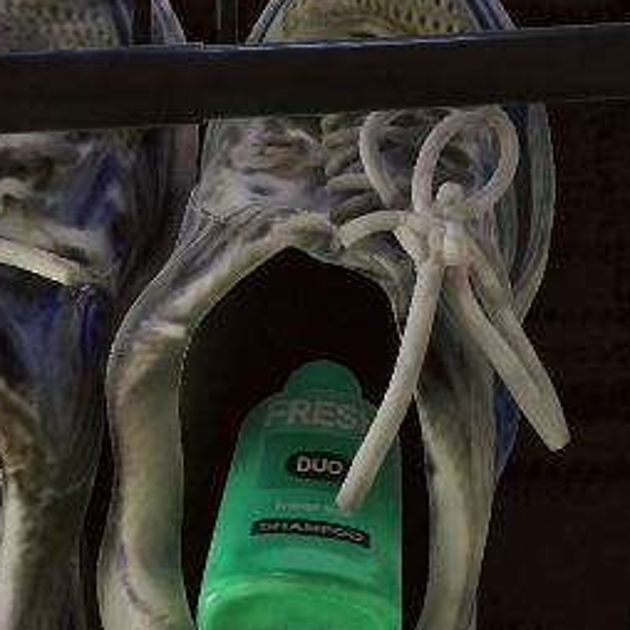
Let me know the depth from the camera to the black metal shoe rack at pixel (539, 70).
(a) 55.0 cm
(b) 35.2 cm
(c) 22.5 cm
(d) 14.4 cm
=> c
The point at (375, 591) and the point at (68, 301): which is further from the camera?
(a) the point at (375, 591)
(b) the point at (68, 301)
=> b
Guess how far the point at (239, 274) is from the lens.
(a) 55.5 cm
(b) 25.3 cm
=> b
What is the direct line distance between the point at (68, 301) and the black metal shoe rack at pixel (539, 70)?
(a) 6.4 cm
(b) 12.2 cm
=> b
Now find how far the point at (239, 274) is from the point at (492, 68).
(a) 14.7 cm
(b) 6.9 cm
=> b
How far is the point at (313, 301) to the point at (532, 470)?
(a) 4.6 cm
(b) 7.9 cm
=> b
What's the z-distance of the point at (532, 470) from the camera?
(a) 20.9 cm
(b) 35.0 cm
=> b
